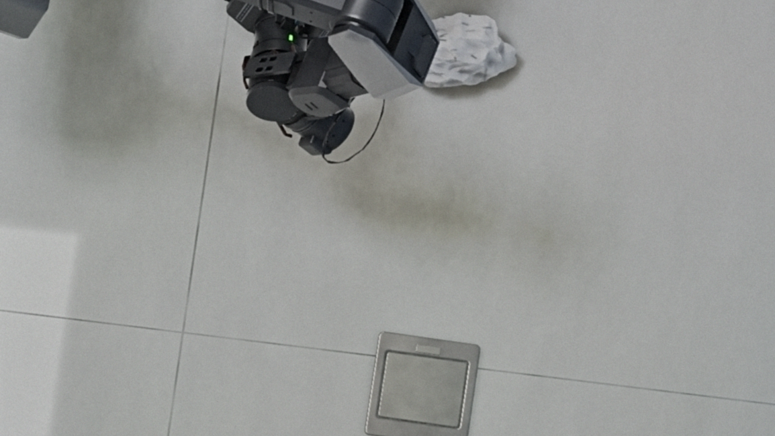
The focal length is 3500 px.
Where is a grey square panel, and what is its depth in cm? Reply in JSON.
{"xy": [383, 426], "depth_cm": 394.4}
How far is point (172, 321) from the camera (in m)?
3.98
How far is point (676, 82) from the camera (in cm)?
404.8
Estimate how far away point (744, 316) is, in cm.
398.2
